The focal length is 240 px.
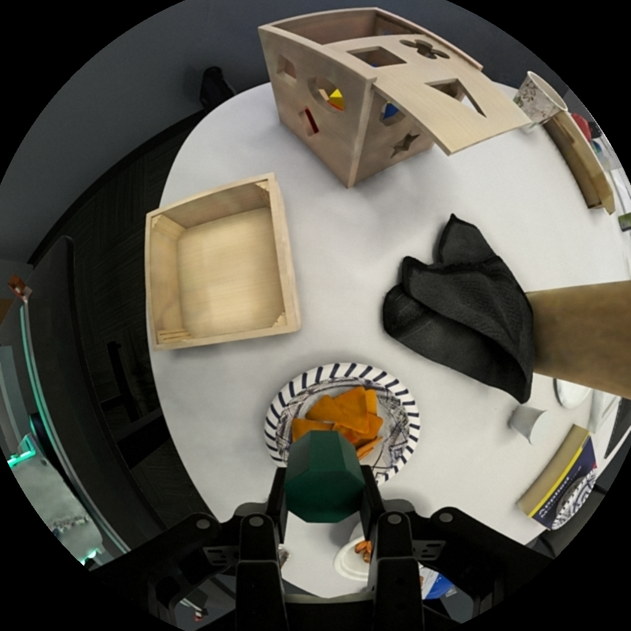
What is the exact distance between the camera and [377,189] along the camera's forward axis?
0.223 metres

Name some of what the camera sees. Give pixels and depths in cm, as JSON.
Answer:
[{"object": "wooden shape sorter cube", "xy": [350, 147], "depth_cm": 15.7}, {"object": "black cloth", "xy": [472, 320], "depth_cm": 16.7}, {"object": "open wooden box", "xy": [198, 240], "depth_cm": 22.3}, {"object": "green octagonal prism", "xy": [323, 470], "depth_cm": 8.3}]

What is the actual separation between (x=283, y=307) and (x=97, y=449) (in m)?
0.264

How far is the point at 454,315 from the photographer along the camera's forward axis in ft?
0.570

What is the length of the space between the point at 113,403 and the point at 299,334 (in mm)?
1263

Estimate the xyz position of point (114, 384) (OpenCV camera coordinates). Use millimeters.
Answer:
(-1247, 427, 1044)

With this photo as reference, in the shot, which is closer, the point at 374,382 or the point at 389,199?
the point at 374,382

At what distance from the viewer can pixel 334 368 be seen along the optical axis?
0.627 feet

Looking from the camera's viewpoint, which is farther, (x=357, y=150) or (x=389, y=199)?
(x=389, y=199)

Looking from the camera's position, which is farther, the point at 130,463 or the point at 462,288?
the point at 130,463

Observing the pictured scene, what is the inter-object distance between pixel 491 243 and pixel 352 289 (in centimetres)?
18.7

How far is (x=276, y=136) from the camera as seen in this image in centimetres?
22.6

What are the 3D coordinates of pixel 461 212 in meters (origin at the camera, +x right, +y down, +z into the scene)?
(0.170, -0.119, 0.219)

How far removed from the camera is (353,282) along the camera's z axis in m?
0.224

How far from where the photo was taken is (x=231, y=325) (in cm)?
22.2

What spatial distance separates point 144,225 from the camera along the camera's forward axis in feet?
3.388

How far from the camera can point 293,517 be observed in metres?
0.227

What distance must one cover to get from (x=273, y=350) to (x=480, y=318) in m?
0.192
